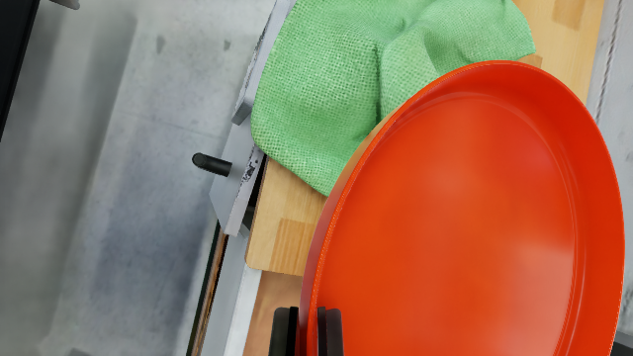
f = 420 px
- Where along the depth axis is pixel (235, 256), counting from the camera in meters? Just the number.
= 0.345
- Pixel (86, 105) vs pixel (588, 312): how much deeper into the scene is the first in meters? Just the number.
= 0.552
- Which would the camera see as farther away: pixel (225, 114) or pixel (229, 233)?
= pixel (225, 114)
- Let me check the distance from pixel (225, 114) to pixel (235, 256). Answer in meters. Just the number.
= 0.540
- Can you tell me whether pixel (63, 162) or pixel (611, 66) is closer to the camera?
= pixel (611, 66)
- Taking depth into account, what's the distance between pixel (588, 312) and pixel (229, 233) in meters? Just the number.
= 0.214
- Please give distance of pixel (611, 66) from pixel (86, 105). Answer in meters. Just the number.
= 0.786
